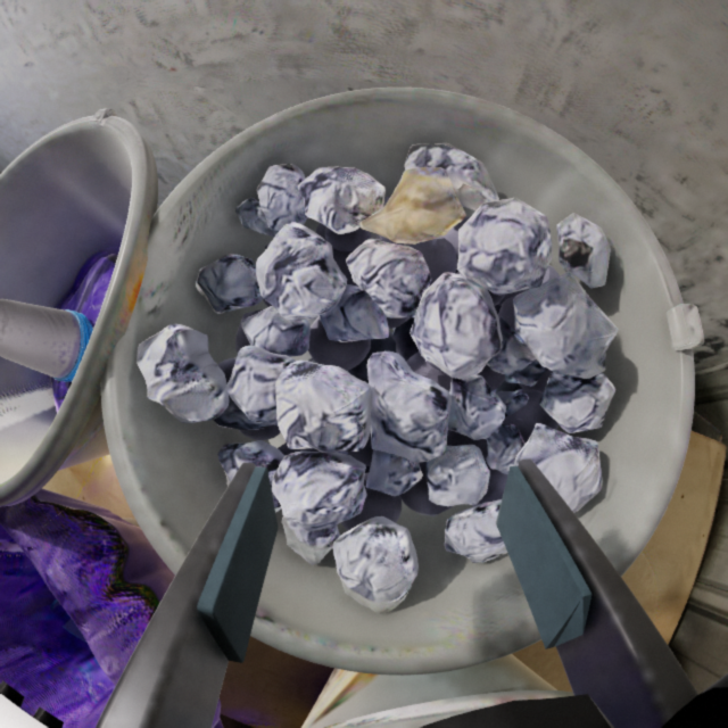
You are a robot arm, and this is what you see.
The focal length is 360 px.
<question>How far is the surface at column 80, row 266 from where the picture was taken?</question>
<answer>The range from the camera to the surface at column 80, row 266 is 0.324 m.</answer>
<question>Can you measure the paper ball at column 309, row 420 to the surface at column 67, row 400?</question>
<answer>In the real scene, the paper ball at column 309, row 420 and the surface at column 67, row 400 are separated by 0.123 m, point to point.</answer>
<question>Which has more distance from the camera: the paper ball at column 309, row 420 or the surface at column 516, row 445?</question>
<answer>Comparing how far the surface at column 516, row 445 and the paper ball at column 309, row 420 are from the camera, the farther is the surface at column 516, row 445.</answer>
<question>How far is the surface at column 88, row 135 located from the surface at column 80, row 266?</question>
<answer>The straight-line distance between the surface at column 88, row 135 and the surface at column 80, row 266 is 0.185 m.</answer>
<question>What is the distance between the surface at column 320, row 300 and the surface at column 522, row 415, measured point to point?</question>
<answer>As the crow flies, the surface at column 320, row 300 to the surface at column 522, row 415 is 0.131 m.</answer>
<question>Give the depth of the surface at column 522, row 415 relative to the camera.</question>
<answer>The surface at column 522, row 415 has a depth from the camera of 0.194 m.</answer>
